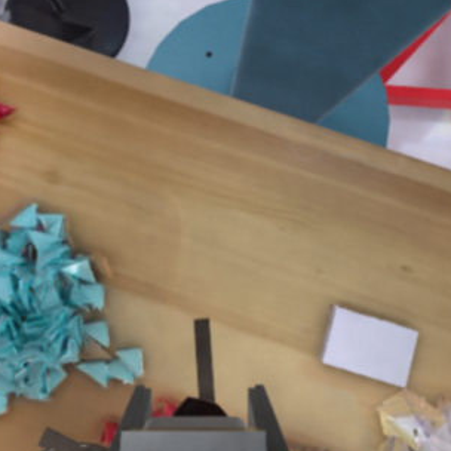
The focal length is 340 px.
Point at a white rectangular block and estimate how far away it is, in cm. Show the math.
Pixel: (352, 347)
Edges: (330, 335), (412, 360)
Size in pixels = sqrt((412 - 330)**2 + (360 - 335)**2) = 86 px
Actual size ~ 6.3 cm
Distance from the camera = focal length * actual size / size in pixels = 340 * 6.3 / 86 = 24.9 cm
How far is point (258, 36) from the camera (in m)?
0.326
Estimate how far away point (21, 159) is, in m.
0.270
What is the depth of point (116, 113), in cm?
27.4
